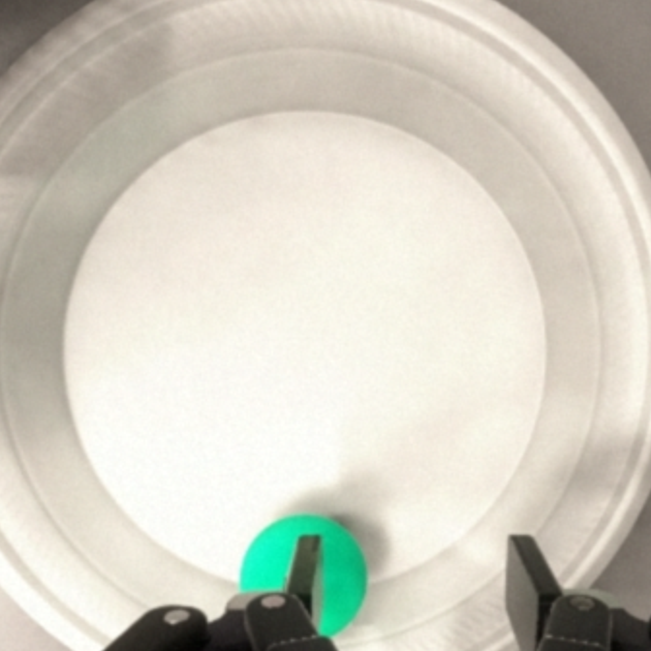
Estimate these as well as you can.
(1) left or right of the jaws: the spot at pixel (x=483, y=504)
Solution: right
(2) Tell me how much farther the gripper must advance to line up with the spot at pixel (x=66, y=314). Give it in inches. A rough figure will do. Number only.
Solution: 2
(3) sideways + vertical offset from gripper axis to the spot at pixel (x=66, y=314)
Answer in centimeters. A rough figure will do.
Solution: left: 11, up: 6
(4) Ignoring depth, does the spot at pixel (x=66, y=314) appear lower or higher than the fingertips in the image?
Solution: higher
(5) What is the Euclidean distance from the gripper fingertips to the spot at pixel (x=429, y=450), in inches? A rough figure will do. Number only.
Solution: 2
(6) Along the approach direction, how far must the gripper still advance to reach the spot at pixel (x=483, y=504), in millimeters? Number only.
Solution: 51
